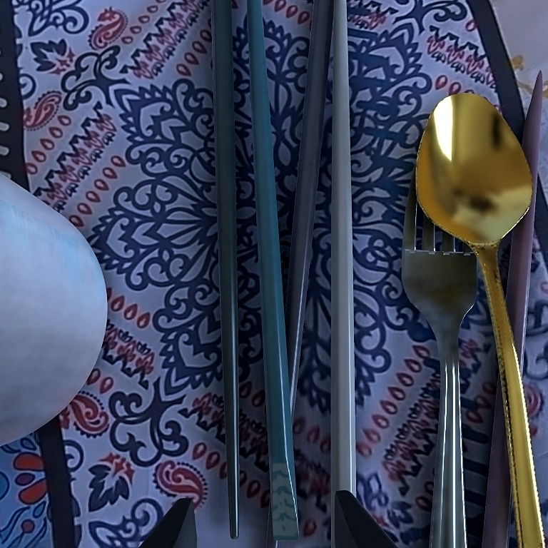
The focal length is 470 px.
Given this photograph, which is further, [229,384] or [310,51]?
[310,51]

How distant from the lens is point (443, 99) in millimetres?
147

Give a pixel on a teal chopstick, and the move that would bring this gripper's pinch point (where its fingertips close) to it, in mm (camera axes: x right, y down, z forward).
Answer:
[282,457], offset (4, 2, 38)

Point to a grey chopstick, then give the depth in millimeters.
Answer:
(302,245), 155 millimeters

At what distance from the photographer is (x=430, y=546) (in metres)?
0.139

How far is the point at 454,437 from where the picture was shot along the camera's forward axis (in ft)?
0.463

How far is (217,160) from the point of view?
6.27 inches

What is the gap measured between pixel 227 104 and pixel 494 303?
0.108 m

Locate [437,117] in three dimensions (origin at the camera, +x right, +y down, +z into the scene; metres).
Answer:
(0.052, -0.050, 0.148)

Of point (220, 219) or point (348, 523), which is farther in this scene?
point (220, 219)

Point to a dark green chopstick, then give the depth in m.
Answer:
(230,253), 0.154 m

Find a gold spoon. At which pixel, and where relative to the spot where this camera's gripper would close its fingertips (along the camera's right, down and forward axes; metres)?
(459, 192), offset (0.063, -0.080, 0.051)

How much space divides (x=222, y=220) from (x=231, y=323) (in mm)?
34

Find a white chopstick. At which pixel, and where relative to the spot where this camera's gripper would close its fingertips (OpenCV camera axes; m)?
(345,281), offset (0.025, -0.051, 0.048)

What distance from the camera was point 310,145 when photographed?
0.161m

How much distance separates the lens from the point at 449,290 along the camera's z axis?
0.509 ft

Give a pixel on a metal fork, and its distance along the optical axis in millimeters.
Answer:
(427, 270), 156 millimeters

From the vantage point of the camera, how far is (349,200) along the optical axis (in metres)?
0.154

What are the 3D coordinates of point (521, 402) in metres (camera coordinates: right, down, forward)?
(0.072, 0.037, 0.135)

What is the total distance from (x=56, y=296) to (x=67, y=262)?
0.014 metres

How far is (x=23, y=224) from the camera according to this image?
0.113 meters

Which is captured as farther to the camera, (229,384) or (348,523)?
(229,384)

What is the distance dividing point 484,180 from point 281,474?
0.113 meters
